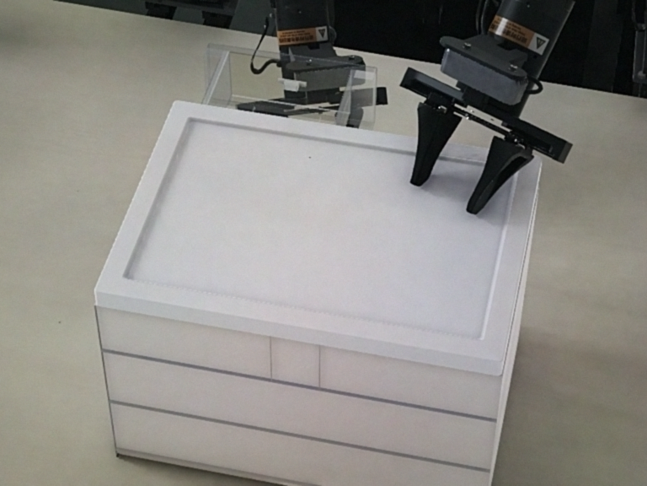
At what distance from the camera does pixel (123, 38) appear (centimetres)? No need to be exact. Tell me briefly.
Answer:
I'd estimate 199 centimetres.
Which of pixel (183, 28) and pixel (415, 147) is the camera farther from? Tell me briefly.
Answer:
Pixel (183, 28) is farther.
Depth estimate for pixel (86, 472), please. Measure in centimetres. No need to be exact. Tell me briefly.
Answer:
Estimated at 156 centimetres.
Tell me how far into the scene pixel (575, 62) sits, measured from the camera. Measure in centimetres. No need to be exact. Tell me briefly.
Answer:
Roughly 251 centimetres.
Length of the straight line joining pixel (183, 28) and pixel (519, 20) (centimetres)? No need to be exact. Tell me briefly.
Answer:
Somewhere around 67 centimetres.
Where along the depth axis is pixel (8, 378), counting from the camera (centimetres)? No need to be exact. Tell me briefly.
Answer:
I'd estimate 163 centimetres.
